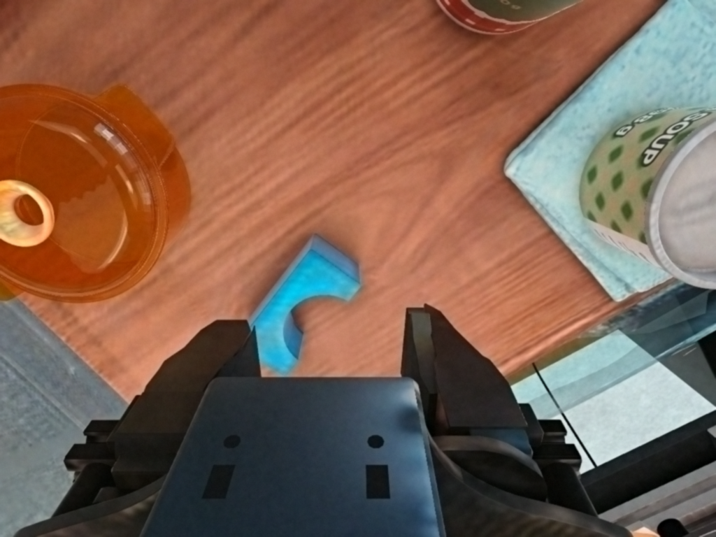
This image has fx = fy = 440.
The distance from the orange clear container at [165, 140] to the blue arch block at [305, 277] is 8.0 cm.
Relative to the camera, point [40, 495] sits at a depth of 27.3 cm.
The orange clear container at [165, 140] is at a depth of 17.2 cm.
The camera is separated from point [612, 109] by 20.0 cm.
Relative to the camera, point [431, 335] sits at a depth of 10.9 cm.
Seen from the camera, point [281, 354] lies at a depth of 21.4 cm.
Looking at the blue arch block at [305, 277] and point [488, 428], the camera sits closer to point [488, 428].
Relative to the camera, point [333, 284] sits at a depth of 20.2 cm.
